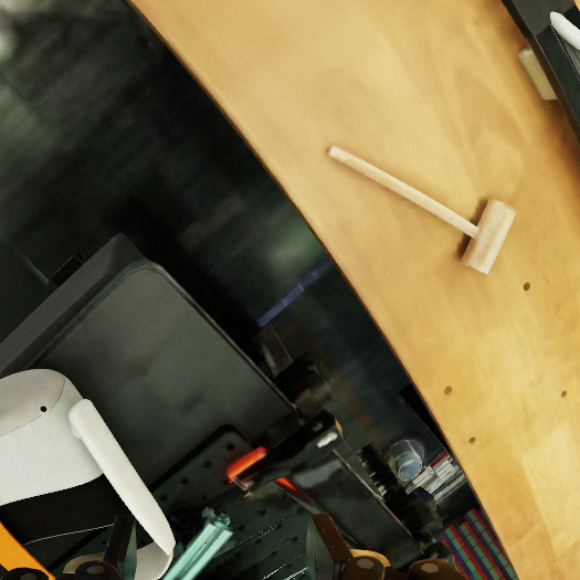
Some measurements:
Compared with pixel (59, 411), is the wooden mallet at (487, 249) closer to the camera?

No

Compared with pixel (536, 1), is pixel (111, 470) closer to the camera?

Yes

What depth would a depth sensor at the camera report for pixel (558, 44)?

Approx. 378 mm

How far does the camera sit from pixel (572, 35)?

Approx. 368 mm

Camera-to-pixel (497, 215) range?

Approx. 436 mm

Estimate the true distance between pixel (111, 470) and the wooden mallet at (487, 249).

Approx. 350 mm

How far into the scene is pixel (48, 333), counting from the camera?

Approx. 389 mm

